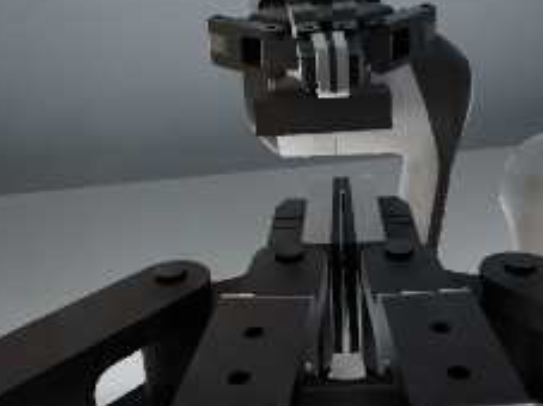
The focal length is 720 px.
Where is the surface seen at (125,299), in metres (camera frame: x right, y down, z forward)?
(-0.021, 0.014, 0.107)

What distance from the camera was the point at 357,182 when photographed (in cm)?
14.9

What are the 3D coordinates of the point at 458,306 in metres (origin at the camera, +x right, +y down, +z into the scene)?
(0.023, 0.013, 0.089)

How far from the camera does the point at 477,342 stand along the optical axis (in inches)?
3.19

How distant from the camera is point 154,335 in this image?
10.4 centimetres

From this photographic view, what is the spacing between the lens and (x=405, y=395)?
0.247ft

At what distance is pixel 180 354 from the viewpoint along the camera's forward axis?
0.110 metres

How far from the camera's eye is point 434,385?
7.4 cm

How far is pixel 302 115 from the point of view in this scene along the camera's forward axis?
46.8 centimetres

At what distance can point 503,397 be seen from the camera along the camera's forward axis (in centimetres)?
7.2

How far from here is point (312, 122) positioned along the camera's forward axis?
470mm

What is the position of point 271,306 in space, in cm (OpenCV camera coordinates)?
(0.0, 1.3, 9.2)
